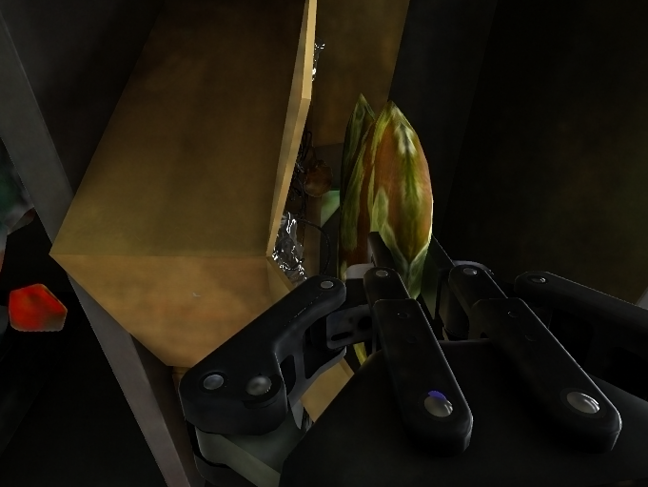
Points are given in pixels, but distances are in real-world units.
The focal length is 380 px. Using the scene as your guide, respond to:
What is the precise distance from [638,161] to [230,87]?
289 mm

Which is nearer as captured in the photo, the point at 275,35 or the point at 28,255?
the point at 275,35

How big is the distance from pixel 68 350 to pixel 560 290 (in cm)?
76.4

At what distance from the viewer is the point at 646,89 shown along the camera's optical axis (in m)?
0.26

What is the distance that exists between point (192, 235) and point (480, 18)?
480 millimetres

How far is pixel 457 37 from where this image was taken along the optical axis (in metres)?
0.49

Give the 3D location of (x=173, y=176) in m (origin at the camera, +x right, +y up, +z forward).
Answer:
(-0.087, 0.039, 0.216)

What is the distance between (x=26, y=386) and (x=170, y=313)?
0.45m

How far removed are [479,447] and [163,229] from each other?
17.5cm

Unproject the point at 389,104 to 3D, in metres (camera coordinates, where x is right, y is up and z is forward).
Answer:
(0.035, 0.075, 0.204)

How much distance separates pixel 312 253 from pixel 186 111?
26.4cm

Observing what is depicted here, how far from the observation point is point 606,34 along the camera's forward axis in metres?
0.30

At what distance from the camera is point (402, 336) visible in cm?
8.7

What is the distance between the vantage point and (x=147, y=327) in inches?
10.35

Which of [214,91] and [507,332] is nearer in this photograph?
[507,332]

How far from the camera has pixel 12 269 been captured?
2.271ft

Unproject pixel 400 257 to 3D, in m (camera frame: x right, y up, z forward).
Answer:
(0.028, -0.005, 0.139)

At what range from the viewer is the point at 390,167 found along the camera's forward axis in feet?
0.47

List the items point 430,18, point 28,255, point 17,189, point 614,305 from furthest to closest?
point 28,255
point 430,18
point 17,189
point 614,305

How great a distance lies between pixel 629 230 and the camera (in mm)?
277

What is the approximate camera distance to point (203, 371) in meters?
0.08

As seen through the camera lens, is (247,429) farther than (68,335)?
No

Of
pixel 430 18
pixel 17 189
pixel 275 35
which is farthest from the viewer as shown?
pixel 430 18
